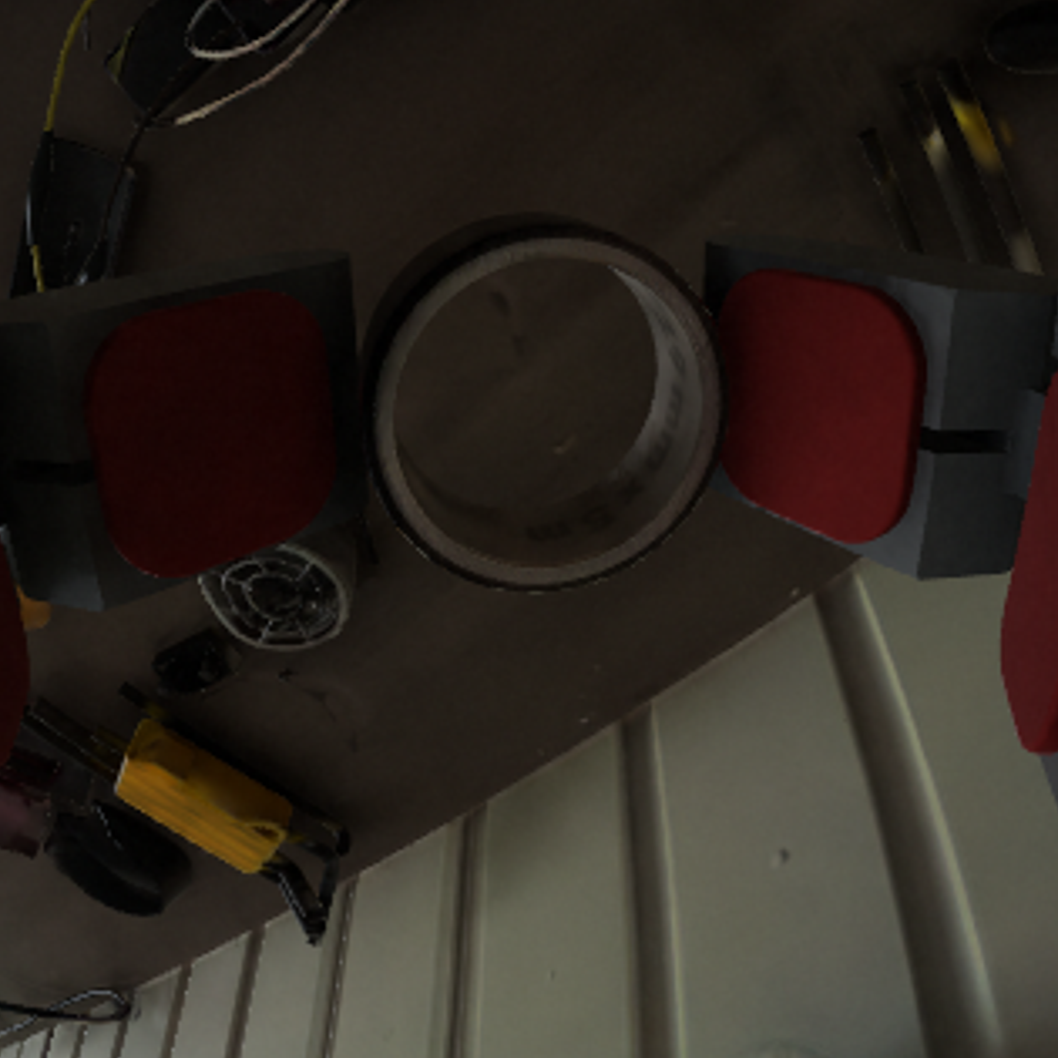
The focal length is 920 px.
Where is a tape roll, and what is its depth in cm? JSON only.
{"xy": [592, 522], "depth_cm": 12.8}
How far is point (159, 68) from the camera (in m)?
0.159
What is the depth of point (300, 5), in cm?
14.4
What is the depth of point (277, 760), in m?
0.331
